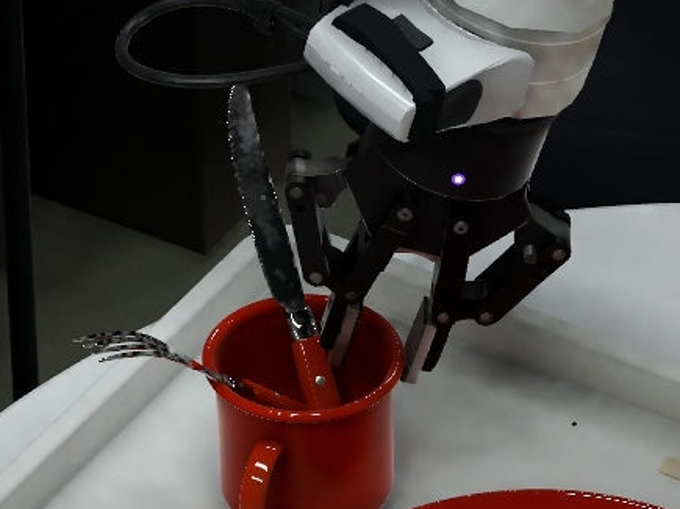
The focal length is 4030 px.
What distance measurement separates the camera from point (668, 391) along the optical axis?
190.6 cm

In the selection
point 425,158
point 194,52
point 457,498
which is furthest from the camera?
point 194,52

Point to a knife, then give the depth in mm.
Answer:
[307, 366], 1857 mm

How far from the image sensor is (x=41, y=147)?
3242mm

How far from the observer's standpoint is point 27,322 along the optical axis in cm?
248.6

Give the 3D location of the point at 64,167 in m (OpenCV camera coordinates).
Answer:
(-0.221, -0.070, 3.240)

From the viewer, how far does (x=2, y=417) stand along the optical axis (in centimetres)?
193.3

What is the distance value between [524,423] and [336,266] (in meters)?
0.16

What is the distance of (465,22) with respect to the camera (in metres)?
1.68

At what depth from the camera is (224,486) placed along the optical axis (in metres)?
1.86

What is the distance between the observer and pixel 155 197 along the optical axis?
3.20m

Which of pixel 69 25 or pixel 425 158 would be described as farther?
pixel 69 25

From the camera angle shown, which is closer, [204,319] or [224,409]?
[224,409]

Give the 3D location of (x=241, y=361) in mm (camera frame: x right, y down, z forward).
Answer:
(-46, 50, 1868)

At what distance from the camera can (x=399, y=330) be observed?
197.2cm

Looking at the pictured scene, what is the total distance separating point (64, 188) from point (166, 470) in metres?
1.38

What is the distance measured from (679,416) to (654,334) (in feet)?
0.25

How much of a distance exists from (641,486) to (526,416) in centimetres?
7.3

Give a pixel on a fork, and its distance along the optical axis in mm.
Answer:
[160,348], 1778 mm
